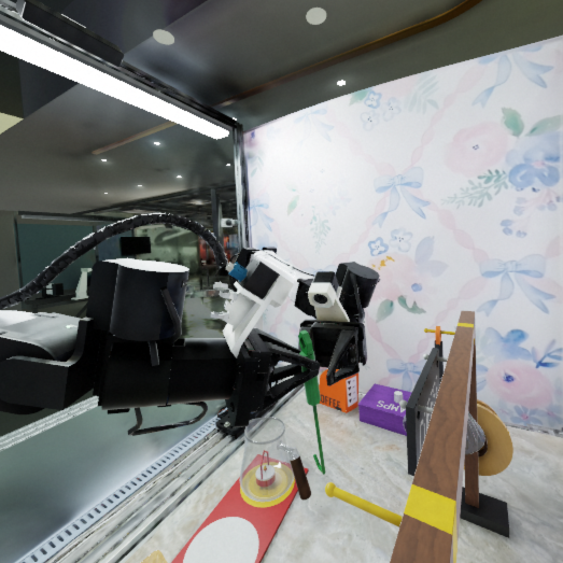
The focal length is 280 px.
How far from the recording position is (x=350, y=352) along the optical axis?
16.34 inches

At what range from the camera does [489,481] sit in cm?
54.4

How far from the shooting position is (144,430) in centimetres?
30.2

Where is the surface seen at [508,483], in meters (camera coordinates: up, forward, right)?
(-0.380, 0.534, 0.433)

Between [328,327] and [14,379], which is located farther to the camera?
[328,327]

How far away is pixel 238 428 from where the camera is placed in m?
0.75

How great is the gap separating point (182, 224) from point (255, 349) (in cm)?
14.2

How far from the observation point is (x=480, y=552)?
43.3 cm

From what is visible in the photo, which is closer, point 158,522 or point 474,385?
point 474,385

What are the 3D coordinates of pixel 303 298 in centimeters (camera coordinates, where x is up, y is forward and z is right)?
(-3.1, 56.0, 4.6)

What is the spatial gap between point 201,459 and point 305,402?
0.32 m

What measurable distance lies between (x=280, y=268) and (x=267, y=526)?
0.45 meters

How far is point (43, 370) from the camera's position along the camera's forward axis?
0.794 feet

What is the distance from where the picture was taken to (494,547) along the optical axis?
43.7 centimetres

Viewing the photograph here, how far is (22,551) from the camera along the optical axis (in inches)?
20.98

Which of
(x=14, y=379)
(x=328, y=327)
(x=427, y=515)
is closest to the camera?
(x=427, y=515)

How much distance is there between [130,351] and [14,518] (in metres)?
0.61

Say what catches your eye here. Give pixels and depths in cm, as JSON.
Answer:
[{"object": "lamp box", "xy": [384, 421], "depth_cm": 72.0}, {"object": "hook", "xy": [311, 397], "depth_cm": 34.8}, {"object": "glass coffee pot", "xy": [268, 459], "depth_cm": 55.2}]
